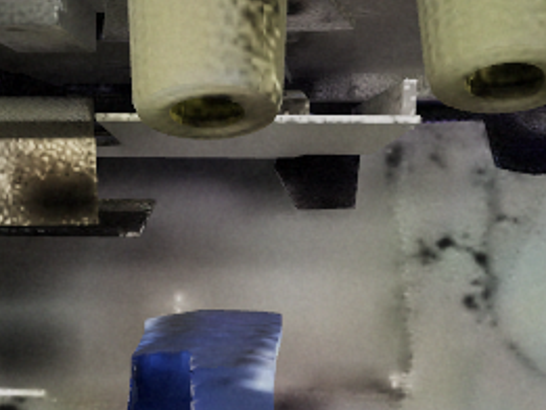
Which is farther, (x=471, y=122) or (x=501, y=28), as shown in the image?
(x=471, y=122)

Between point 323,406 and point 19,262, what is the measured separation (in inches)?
5.09

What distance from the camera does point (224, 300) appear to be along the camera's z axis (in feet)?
1.073

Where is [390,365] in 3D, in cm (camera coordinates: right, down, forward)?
(4.4, 6.1, 32.9)

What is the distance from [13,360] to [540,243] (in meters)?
0.206

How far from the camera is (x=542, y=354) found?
33.0cm

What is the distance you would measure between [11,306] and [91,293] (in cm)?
3.2

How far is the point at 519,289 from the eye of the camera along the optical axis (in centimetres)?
32.9

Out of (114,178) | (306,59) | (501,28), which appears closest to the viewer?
(501,28)

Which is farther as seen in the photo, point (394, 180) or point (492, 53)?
point (394, 180)

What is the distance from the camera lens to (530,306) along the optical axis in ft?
1.080

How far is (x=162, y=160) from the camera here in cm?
32.4

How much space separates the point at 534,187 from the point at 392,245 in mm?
56

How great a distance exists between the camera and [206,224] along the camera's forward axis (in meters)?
0.325

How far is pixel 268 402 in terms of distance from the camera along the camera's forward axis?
113 millimetres

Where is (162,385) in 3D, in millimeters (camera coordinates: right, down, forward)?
(-17, 28, 132)

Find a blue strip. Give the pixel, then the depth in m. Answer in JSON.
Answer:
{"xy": [195, 388], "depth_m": 0.115}

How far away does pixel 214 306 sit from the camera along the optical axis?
32.7 cm
